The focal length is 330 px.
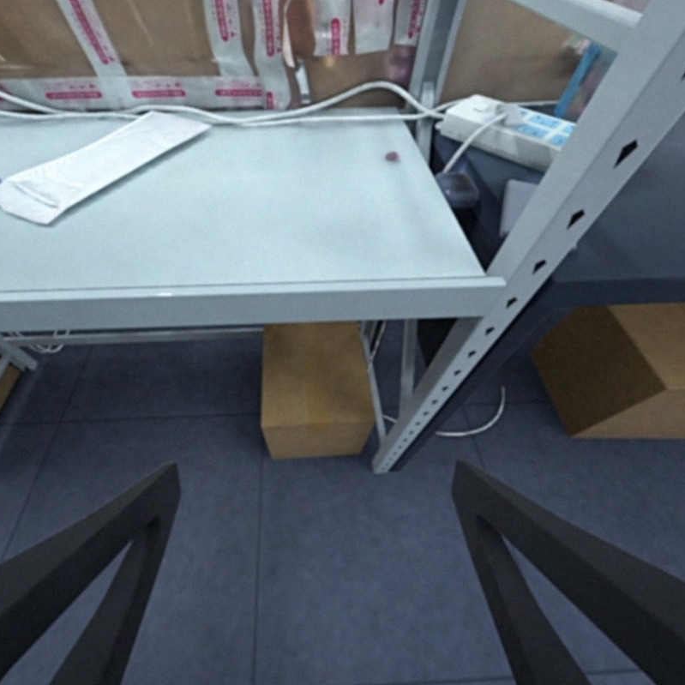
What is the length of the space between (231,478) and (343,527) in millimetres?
328

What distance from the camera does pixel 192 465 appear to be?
923 mm

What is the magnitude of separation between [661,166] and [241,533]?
106.7 cm

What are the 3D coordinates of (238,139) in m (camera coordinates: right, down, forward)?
(-0.162, -0.311, 0.440)

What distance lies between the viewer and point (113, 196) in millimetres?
344

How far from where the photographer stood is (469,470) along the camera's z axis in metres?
0.103

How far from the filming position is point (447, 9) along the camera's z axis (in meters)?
0.431

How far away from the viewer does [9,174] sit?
351 millimetres

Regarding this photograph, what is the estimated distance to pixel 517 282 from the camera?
0.324 metres

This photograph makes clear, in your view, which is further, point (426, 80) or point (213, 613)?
point (213, 613)

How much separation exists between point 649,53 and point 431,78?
414mm

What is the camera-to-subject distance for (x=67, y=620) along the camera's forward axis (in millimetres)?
725

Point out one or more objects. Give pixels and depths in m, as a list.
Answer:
- white cables [271,117]: 0.470 m
- white paper packaging [17,195]: 0.325 m

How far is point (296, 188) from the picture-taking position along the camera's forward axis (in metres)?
0.382

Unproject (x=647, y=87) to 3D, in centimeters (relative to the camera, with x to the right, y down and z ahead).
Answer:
(16.5, -14.6, 19.1)

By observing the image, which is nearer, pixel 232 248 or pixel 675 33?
pixel 675 33

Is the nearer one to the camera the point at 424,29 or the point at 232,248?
the point at 232,248

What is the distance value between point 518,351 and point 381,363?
1.637 feet
